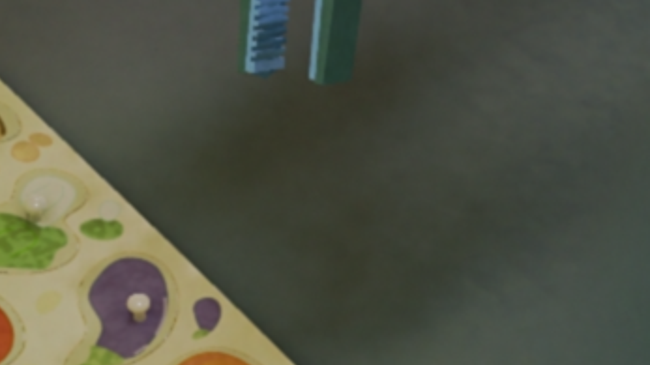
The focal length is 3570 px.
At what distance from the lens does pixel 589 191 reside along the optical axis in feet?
5.368

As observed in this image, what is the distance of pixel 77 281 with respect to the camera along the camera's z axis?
5.241ft

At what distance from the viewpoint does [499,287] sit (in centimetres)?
159.4

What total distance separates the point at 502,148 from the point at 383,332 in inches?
5.08

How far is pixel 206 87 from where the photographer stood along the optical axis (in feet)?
5.572

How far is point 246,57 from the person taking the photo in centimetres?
136.7

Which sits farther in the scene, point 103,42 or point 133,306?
point 103,42

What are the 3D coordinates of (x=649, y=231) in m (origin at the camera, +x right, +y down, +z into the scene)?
(0.147, 0.022, 1.616)

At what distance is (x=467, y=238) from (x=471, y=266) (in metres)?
0.018

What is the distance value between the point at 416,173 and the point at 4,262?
0.195m

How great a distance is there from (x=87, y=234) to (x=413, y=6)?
0.219m

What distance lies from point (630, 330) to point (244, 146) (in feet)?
0.699

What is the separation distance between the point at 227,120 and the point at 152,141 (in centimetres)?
3.7

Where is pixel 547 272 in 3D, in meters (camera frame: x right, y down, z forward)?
(0.100, 0.040, 1.600)

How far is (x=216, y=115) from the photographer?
1.684 meters

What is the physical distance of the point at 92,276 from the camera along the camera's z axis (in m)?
1.599

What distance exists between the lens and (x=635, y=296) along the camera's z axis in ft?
5.206

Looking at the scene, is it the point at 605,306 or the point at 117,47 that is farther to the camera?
the point at 117,47

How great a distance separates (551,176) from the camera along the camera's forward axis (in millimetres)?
1644

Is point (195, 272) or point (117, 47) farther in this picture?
point (117, 47)

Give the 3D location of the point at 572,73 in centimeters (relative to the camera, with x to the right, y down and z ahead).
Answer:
(11.8, -5.2, 169.4)
